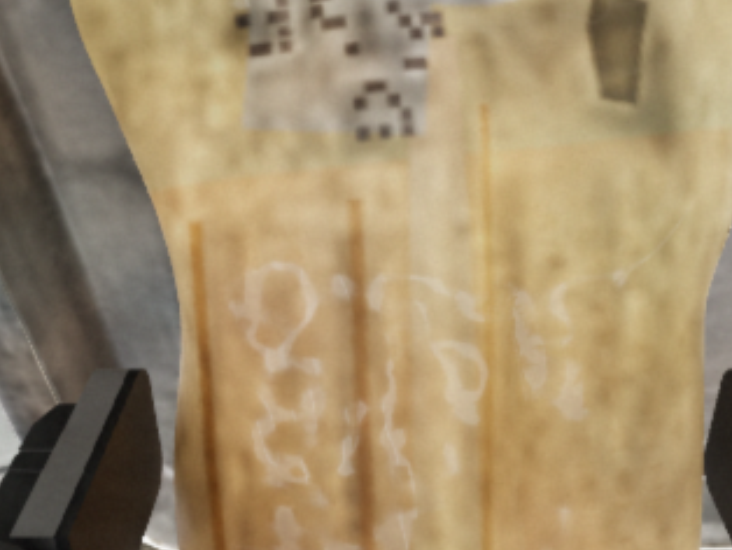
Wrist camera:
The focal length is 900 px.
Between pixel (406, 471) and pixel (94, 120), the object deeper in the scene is pixel (94, 120).
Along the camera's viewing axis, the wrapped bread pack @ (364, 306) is 11.7 centimeters out.
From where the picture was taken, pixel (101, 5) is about 13.4 centimeters away.
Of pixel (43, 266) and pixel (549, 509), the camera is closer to pixel (549, 509).
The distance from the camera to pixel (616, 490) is 11.8 centimeters.
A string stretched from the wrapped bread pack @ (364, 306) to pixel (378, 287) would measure 0.3 centimeters.
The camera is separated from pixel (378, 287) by 11.6 centimeters.
